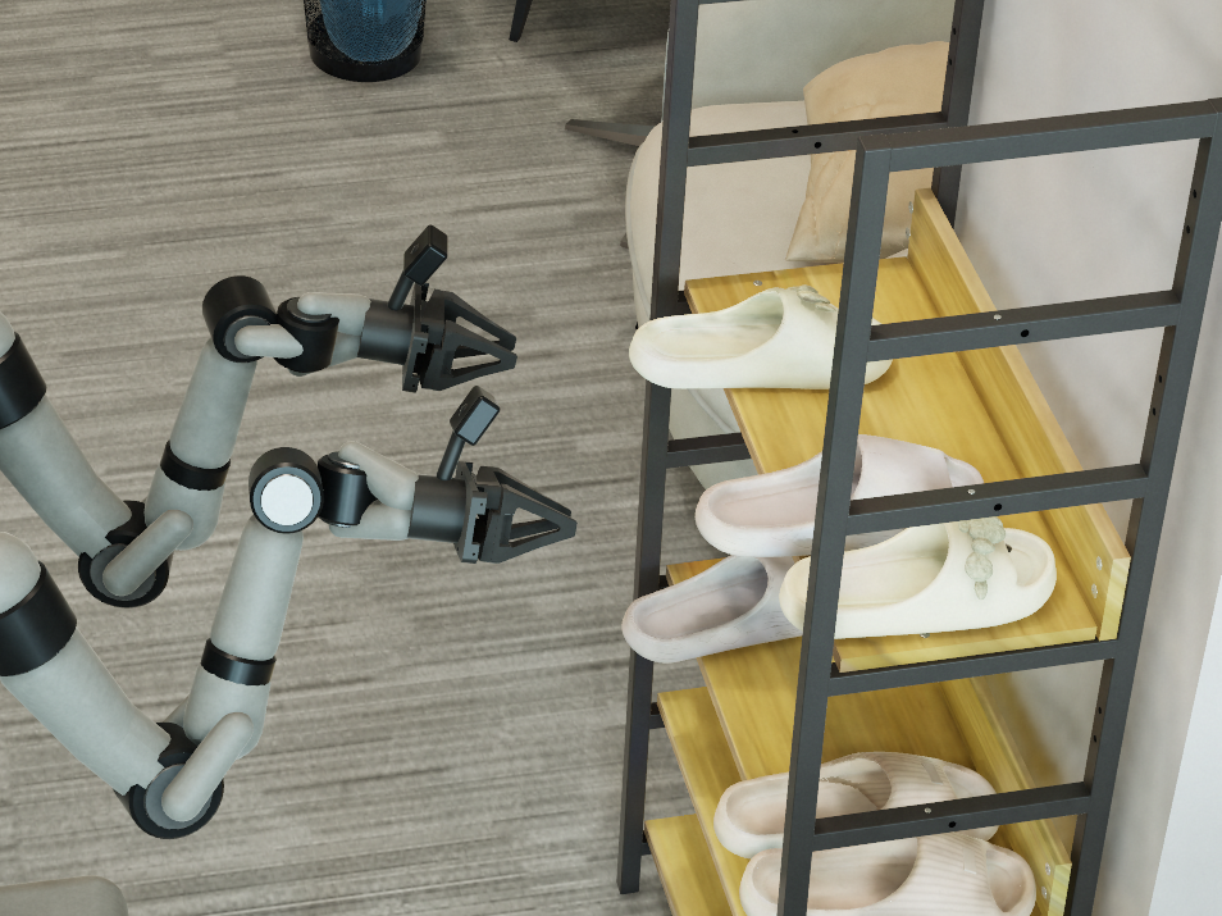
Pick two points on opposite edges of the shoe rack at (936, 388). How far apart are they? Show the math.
True span ≈ 79.7 cm
Edges: (900, 839), (950, 30)
Span in pixels = sqrt((950 - 900)^2 + (839 - 30)^2) = 811 px
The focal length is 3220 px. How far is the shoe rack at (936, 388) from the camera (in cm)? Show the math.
Depth = focal length * true span / span in pixels = 3220 * 79.7 / 811 = 316.4 cm
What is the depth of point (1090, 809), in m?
2.982
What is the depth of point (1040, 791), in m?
2.976
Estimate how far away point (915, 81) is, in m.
4.059
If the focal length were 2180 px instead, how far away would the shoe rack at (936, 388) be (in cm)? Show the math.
Depth = focal length * true span / span in pixels = 2180 * 79.7 / 811 = 214.2 cm
